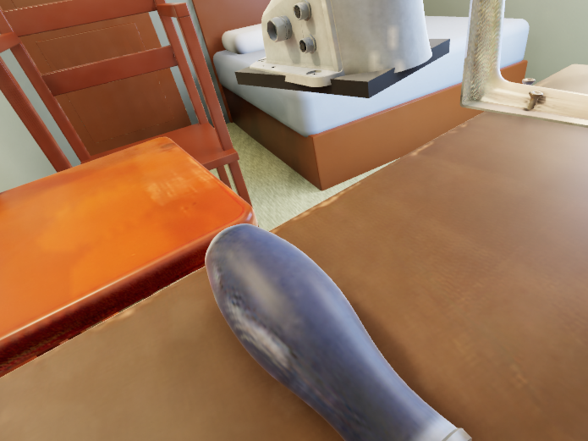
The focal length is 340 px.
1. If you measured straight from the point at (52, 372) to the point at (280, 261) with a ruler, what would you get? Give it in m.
0.078 m or so.
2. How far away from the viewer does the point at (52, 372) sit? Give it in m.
Roughly 0.106 m from the viewpoint.
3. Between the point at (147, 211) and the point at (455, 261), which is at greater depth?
The point at (147, 211) is more distant.
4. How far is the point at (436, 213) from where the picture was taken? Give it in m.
Roughly 0.130 m from the viewpoint.
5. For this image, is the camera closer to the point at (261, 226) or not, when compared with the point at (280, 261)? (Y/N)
N
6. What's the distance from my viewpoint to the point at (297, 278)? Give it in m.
It's roughly 0.079 m from the lens.
